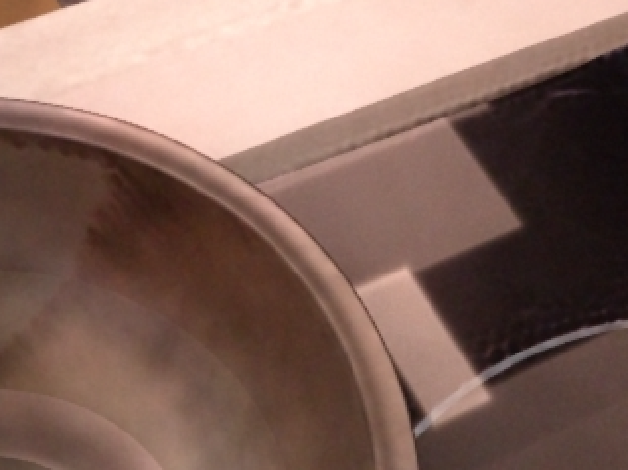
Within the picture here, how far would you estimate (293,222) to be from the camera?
129 mm

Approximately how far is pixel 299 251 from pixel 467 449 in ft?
0.14

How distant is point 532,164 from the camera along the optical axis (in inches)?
7.16

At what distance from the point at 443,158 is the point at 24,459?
0.250 feet

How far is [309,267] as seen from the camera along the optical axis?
4.93 inches

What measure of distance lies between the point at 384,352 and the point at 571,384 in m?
0.05

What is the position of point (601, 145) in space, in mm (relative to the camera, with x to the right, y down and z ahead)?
(44, -14, 184)

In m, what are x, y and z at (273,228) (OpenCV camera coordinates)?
(-0.004, -0.001, 0.128)

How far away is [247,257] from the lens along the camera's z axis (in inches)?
5.20

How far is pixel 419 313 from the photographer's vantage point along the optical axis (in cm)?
16.7

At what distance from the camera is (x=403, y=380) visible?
6.33 inches

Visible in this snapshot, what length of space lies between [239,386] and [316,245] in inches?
0.84

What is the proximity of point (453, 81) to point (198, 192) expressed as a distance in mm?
72

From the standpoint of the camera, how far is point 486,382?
0.16 meters

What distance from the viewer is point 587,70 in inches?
7.61

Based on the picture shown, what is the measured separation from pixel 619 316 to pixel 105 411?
0.07 metres

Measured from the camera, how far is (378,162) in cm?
18.2

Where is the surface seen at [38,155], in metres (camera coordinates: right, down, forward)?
(-0.031, -0.009, 0.139)
